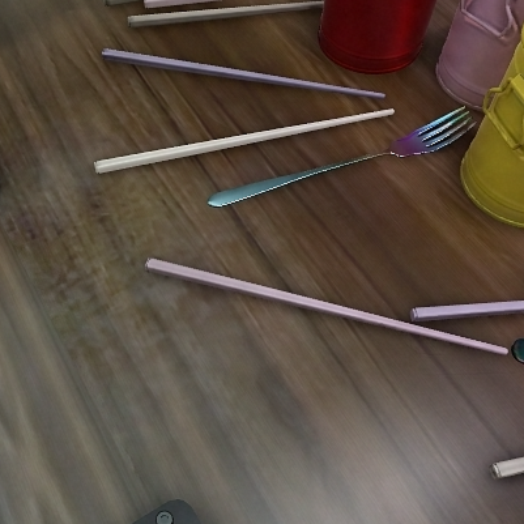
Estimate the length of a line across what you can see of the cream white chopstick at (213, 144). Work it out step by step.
Actual size ~ 23.6 cm
Opposite edges: (95, 167), (394, 109)
Size in pixels = sqrt((394 - 95)**2 + (167 - 109)**2) = 305 px
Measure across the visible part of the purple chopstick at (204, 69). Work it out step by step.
Actual size ~ 23.5 cm
Opposite edges: (102, 53), (383, 98)
Size in pixels = sqrt((383 - 102)**2 + (98 - 53)**2) = 285 px
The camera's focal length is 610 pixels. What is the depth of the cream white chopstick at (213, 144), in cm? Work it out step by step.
Distance from the camera = focal length * actual size / size in pixels = 610 * 23.6 / 305 = 47.2 cm
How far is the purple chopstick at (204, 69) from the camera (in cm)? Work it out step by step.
Distance from the camera = focal length * actual size / size in pixels = 610 * 23.5 / 285 = 50.3 cm
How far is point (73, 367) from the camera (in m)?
0.384
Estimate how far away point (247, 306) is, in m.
0.401
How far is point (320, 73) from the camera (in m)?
0.503
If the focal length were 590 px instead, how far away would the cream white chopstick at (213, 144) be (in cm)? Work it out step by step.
Distance from the camera = focal length * actual size / size in pixels = 590 * 23.6 / 305 = 45.7 cm
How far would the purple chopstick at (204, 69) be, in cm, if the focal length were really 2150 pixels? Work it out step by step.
Distance from the camera = focal length * actual size / size in pixels = 2150 * 23.5 / 285 = 177.3 cm
